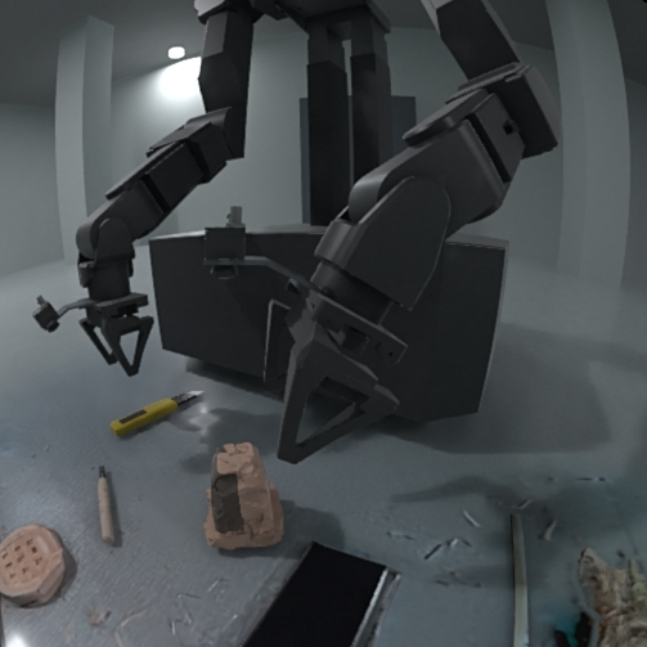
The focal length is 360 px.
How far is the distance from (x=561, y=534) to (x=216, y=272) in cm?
40.4

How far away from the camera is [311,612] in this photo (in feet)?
0.67

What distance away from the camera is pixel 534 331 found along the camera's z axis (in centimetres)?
96.8

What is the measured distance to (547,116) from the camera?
275mm

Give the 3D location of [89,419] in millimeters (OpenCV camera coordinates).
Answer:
(-365, 138, 465)

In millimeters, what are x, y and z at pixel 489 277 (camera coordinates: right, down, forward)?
(184, -57, 375)

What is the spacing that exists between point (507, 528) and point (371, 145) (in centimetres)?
62.0

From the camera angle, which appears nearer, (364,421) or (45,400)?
(364,421)

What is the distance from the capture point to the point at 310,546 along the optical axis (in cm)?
26.9

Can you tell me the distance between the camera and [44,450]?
37.8cm

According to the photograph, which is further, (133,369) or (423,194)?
(133,369)

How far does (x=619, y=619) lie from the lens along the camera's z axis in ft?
0.52

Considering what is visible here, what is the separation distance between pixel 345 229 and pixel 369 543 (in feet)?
0.87

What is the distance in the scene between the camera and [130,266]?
0.41 m

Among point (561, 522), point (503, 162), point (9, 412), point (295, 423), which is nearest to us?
point (295, 423)

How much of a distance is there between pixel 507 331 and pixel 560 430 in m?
0.52

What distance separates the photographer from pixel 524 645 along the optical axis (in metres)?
0.16
